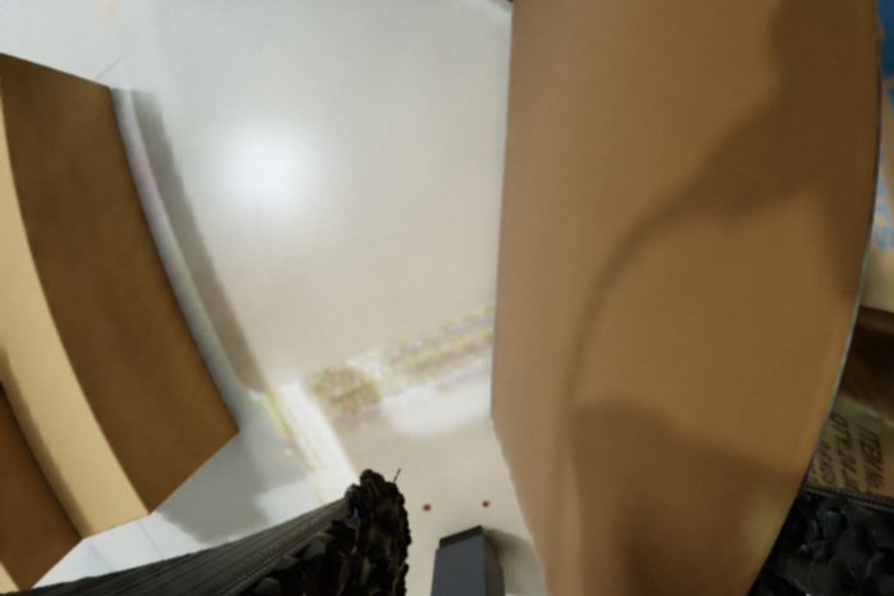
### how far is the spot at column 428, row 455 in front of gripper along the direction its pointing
26.2 cm

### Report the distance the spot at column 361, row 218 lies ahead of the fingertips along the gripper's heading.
27.0 cm

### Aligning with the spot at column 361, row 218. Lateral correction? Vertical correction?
10.3 cm to the left, 4.4 cm up

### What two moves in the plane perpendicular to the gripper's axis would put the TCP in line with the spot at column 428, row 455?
6.1 cm to the left, 13.5 cm down

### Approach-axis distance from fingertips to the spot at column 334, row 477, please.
25.8 cm

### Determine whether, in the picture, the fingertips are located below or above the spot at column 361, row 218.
below

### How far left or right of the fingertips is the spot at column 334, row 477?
13.9 cm to the left

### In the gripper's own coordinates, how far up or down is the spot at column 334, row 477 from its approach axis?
15.6 cm down

